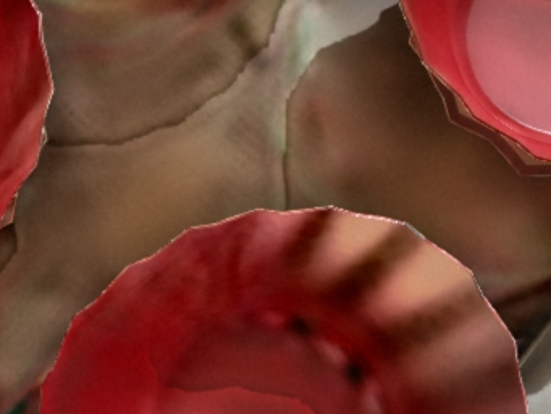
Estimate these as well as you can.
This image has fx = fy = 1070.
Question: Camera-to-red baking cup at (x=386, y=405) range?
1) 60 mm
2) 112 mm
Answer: 2) 112 mm

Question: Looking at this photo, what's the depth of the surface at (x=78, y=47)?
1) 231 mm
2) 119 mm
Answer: 2) 119 mm

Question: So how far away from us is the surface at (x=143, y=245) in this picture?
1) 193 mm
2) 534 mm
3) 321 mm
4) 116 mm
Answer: 4) 116 mm

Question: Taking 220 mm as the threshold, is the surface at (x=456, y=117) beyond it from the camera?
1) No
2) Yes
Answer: 1) No

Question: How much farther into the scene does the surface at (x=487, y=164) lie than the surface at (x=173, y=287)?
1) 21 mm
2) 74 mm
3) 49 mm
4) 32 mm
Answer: 1) 21 mm

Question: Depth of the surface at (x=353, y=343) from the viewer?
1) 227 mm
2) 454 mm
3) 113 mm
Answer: 3) 113 mm

